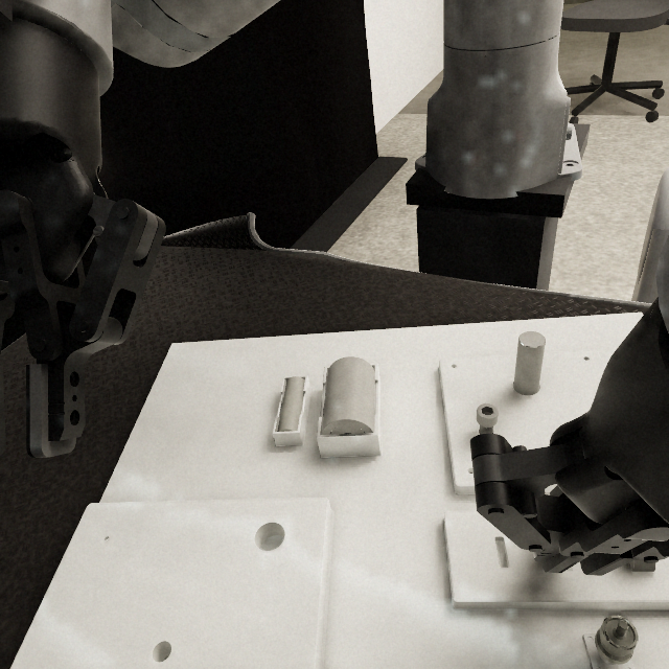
Q1. Compute the norm of the vector from the large gray cylinder at pixel (342, 398) to pixel (15, 649). [cm] Don't use digits.
A1. twenty-two centimetres

Q2. Compute the norm of the vector from the dark socket-head screw at pixel (484, 415) to the thin gray cylinder at pixel (291, 413). [cm] Don't use digits.
A2. thirteen centimetres

Q3. Compute the norm of the vector from pixel (445, 406) to the gray peg at pixel (534, 354). [cm] Don't use digits.
A3. seven centimetres

Q4. Compute the norm of the vector from pixel (17, 14) to pixel (342, 572). [cm] Don't use digits.
A4. twenty-nine centimetres

Q5. Compute the norm of the vector from pixel (459, 71) to pixel (586, 335). [cm] Don't use digits.
A5. twenty-nine centimetres

Q6. Estimate the distance between the camera and the large gray cylinder at pixel (342, 398). [cm] Don't use digits.
A6. thirty-four centimetres

Q7. In this image, which is closer: pixel (586, 335) or pixel (342, 572)?
A7. pixel (342, 572)

